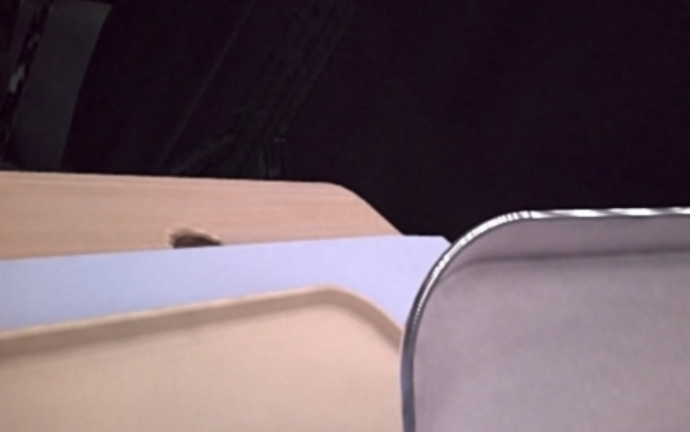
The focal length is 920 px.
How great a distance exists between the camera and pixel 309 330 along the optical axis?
1.668 feet

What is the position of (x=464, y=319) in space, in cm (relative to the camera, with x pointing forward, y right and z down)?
(19.6, 2.5, 2.2)

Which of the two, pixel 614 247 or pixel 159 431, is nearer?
pixel 614 247

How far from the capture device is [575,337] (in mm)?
208

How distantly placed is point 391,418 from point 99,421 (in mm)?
167

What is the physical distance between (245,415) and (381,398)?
9.8 cm

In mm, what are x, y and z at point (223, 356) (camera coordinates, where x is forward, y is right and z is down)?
(444, -58, 67)

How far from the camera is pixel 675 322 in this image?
0.725ft

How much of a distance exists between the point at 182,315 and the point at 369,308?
0.145 metres

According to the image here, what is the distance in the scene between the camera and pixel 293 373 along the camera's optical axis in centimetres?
46.4

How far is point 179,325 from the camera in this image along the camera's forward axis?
0.438 m

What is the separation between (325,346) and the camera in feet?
1.650

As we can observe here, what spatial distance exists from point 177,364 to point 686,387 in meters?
0.255

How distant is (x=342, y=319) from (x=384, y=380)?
5.0cm

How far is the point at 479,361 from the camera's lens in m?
0.197

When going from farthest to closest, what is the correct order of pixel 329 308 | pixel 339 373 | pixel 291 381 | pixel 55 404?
pixel 329 308 > pixel 339 373 > pixel 291 381 > pixel 55 404

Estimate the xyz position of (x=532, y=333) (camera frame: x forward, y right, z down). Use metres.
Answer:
(0.203, 0.041, 0.026)

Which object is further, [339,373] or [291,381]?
[339,373]

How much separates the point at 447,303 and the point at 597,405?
0.046 metres

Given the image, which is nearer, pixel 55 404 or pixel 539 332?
pixel 539 332

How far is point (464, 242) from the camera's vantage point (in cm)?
17.7

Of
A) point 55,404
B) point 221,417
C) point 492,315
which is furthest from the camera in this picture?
point 221,417

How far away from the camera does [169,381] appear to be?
1.333 feet
